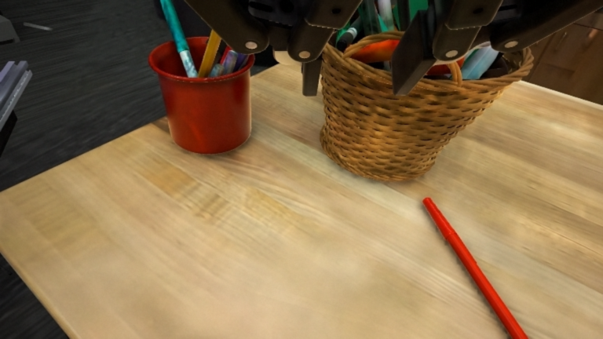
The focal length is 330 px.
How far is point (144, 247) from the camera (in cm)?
23.4
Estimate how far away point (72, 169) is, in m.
0.286
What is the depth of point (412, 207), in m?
0.284
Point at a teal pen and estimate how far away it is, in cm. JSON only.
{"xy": [168, 4], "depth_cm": 29.7}
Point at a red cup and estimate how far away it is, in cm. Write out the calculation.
Position in the image: (224, 111)
Edges: (161, 95), (250, 100)
Span in the image = √((250 - 161)² + (100 - 95)²) = 89 px
Actual span ≈ 7.6 cm
Depth = focal length · actual span / span in the image = 330 · 7.6 / 89 = 28.2 cm
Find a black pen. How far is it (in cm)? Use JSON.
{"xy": [357, 27], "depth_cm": 26.7}
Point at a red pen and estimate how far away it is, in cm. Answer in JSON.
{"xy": [486, 288], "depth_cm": 22.2}
